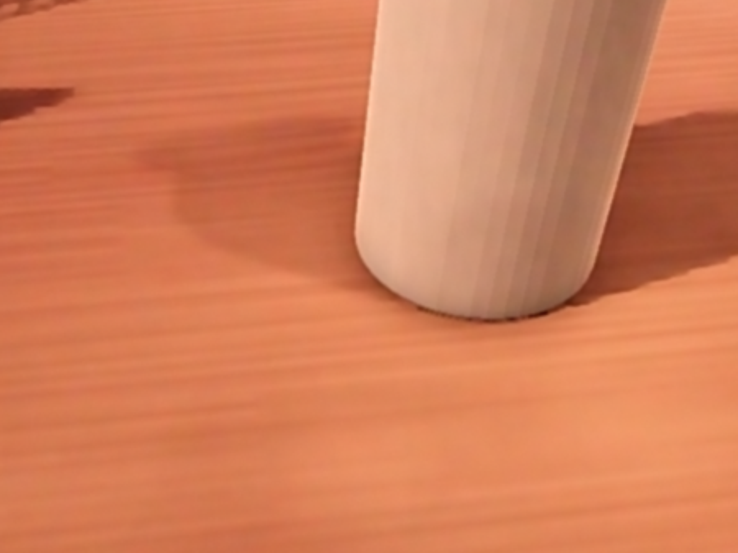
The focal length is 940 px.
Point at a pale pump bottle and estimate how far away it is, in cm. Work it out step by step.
Position in the image: (522, 100)
Edge pixels: (373, 55), (644, 85)
Span in the image = sqrt((644 - 373)^2 + (85 - 55)^2) = 273 px
True span ≈ 6.5 cm
Depth = focal length * true span / span in the image = 940 * 6.5 / 273 = 22.4 cm
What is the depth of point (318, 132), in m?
0.328
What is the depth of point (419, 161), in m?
0.236
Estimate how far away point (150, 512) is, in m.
0.219
